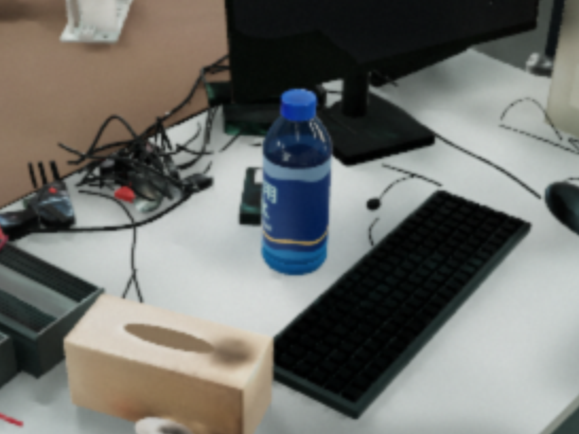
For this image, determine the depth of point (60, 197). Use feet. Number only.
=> 5.0
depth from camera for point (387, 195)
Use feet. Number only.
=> 5.1
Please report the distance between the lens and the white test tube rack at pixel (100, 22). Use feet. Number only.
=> 6.5
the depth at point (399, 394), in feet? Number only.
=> 4.0
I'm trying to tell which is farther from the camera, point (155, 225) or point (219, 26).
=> point (219, 26)
